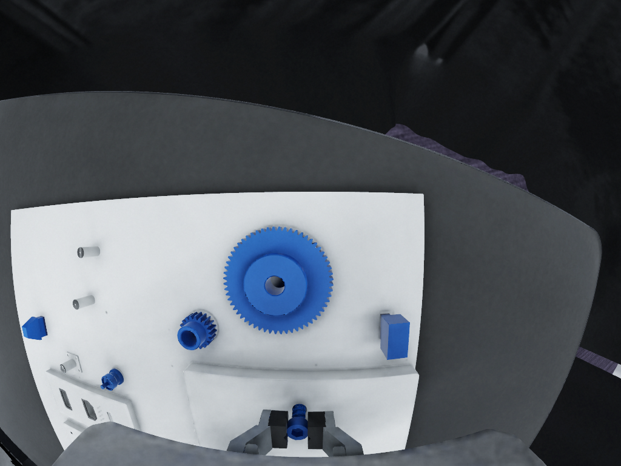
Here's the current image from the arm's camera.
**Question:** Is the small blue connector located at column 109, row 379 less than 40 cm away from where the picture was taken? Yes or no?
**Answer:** Yes

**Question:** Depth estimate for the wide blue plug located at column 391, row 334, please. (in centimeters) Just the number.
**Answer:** 13.4

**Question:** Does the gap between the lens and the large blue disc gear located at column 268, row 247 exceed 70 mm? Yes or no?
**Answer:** Yes

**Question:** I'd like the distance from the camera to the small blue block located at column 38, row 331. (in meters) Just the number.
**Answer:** 0.149

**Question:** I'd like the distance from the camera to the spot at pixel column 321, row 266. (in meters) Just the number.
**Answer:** 0.151

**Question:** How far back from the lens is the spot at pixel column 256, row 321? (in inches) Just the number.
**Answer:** 5.9

